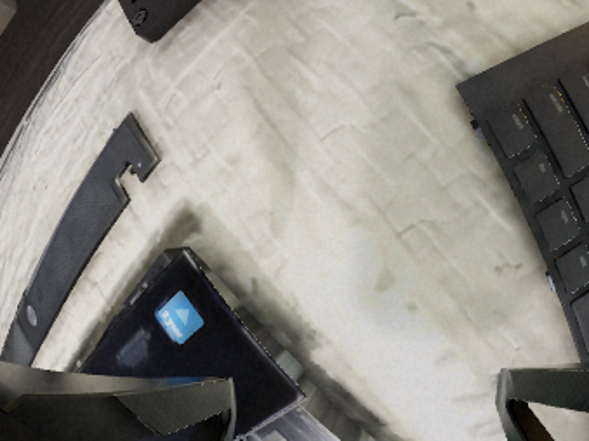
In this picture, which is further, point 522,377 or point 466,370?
point 466,370

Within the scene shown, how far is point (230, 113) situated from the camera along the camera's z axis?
0.498 ft

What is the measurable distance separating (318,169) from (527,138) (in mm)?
86

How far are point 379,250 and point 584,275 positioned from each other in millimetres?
86

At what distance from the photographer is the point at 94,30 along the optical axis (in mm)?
188

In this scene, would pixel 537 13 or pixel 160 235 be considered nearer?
pixel 537 13

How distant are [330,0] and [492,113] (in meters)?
0.092

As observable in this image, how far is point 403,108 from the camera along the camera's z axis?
13.0 cm

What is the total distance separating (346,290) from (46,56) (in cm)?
136.6

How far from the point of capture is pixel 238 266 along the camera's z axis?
0.501ft

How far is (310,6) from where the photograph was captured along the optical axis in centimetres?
14.0

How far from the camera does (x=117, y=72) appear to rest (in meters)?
0.178

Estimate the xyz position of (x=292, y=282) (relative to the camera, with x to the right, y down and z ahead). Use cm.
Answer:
(-0.1, 2.6, 14.6)

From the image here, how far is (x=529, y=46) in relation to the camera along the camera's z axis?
0.110 m

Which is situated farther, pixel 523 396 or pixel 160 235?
pixel 160 235

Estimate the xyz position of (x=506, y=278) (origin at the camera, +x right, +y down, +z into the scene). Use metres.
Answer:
(0.083, 0.026, 0.119)

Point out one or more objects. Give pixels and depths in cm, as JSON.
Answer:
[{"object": "black speaker cover strip", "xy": [125, 141], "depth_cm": 16.7}]

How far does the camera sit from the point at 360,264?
13.8 centimetres
